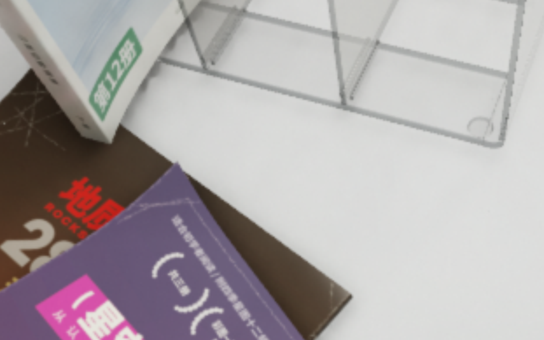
**Depth reading at the surface at (x=156, y=77)?
a: 38 centimetres
b: 71 centimetres**
a

**how far apart the surface at (x=156, y=77) and the surface at (x=543, y=149)
a: 21 centimetres
b: 61 centimetres
c: 35 centimetres
d: 12 centimetres**
a

**Report the depth difference of the surface at (x=153, y=60) with respect to the surface at (x=543, y=149).
a: 2 centimetres
b: 3 centimetres
c: 7 centimetres
d: 5 centimetres**
c

**How far away from the viewer does the surface at (x=116, y=9) sit?
a: 158 centimetres
b: 34 centimetres
c: 73 centimetres
d: 340 centimetres**
b

**please estimate depth for the surface at (x=154, y=258)
a: 300 centimetres
b: 64 centimetres
c: 139 centimetres
d: 30 centimetres**
d

